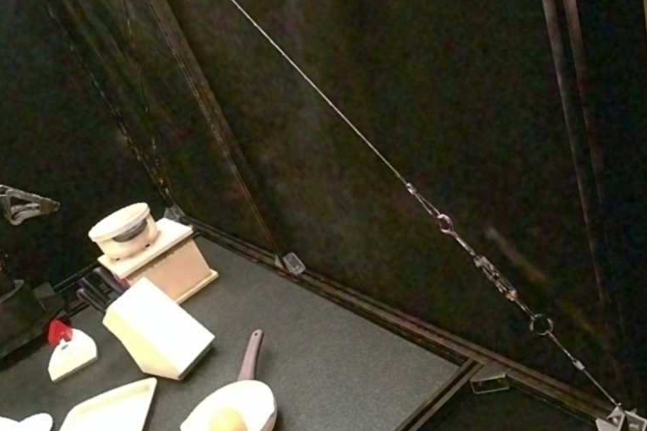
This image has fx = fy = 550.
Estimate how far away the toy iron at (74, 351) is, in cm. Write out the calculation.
Physical span ≈ 7.3 cm
Edges: (54, 351), (97, 351)
Span in pixels = 97 - 54 = 43 px
Distance = focal length × physical span / span in pixels = 550 × 7.3 / 43 = 93.4 cm
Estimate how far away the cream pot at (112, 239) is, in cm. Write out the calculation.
Physical span ≈ 10.3 cm
Edges: (98, 245), (152, 218)
Span in pixels = √((152 - 98)² + (245 - 218)²) = 60 px
Distance = focal length × physical span / span in pixels = 550 × 10.3 / 60 = 94.4 cm
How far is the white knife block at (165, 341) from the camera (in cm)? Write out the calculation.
Physical span ≈ 14.4 cm
Edges: (118, 299), (193, 366)
Span in pixels = √((193 - 118)² + (366 - 299)²) = 101 px
Distance = focal length × physical span / span in pixels = 550 × 14.4 / 101 = 78.4 cm
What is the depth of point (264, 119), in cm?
70.3
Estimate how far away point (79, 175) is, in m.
1.274
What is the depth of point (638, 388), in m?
0.413
